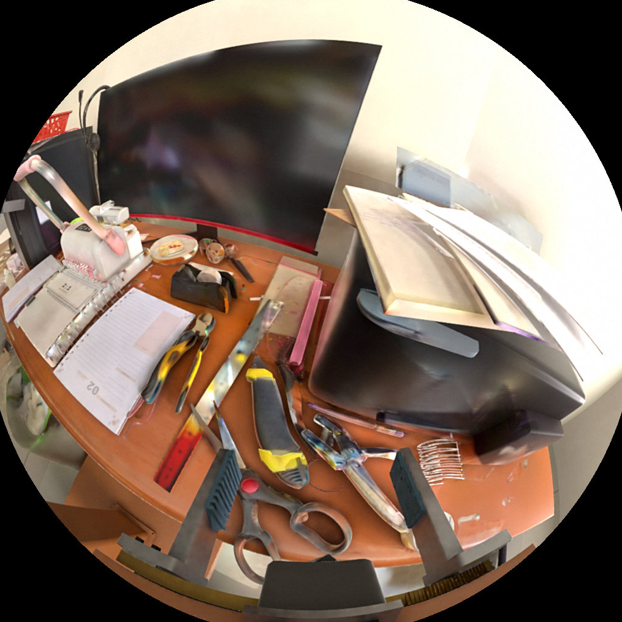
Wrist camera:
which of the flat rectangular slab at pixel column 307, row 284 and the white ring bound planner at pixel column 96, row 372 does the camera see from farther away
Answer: the flat rectangular slab
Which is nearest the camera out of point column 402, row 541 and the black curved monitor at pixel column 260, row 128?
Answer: point column 402, row 541
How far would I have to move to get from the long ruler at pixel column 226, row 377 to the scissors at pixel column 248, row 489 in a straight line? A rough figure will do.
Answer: around 14 centimetres
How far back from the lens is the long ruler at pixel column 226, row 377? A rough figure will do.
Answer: around 27 centimetres
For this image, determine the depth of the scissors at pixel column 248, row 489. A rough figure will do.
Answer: around 17 centimetres
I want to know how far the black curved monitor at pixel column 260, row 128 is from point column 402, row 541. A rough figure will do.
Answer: around 58 centimetres
